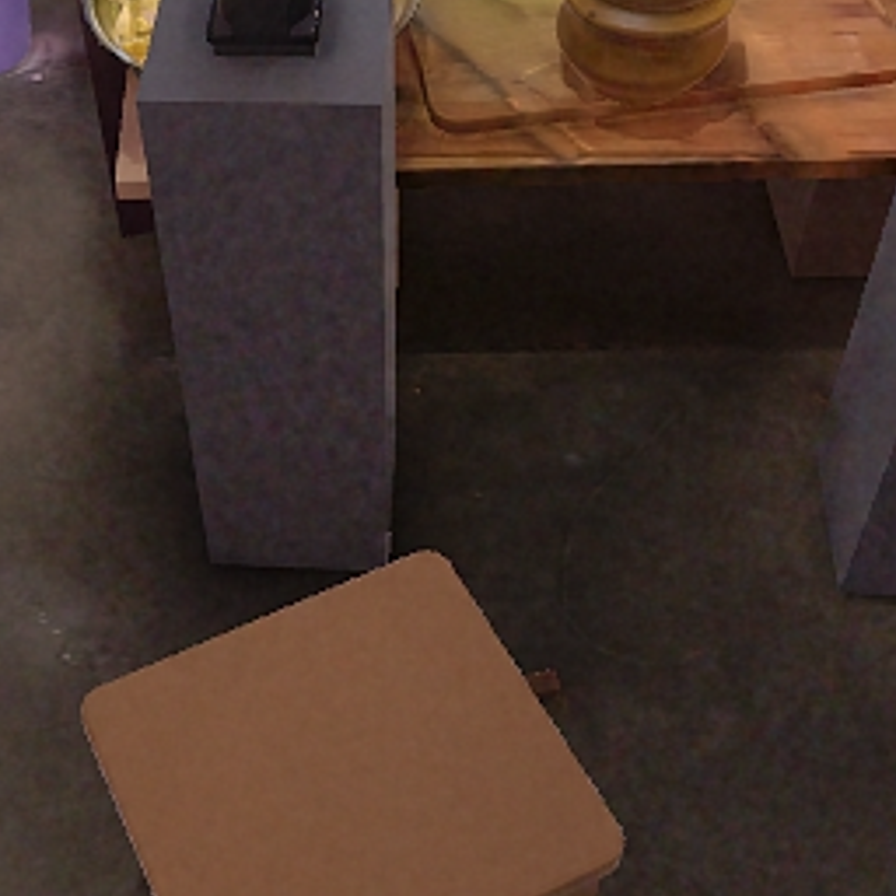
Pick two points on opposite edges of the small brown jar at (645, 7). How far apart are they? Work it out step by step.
True size ≈ 12.1 cm
Opposite edges: (560, 7), (731, 7)
Size in the image = 731 − 560 = 171 px
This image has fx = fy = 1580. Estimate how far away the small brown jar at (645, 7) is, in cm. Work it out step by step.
Depth = focal length × true size ÷ size in the image = 1580 × 12.1 ÷ 171 = 111.8 cm
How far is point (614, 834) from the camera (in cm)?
84.4
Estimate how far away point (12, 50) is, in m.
1.67
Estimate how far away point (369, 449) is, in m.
1.12
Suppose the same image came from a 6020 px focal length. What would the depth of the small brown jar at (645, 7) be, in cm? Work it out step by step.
Depth = focal length × true size ÷ size in the image = 6020 × 12.1 ÷ 171 = 426.0 cm
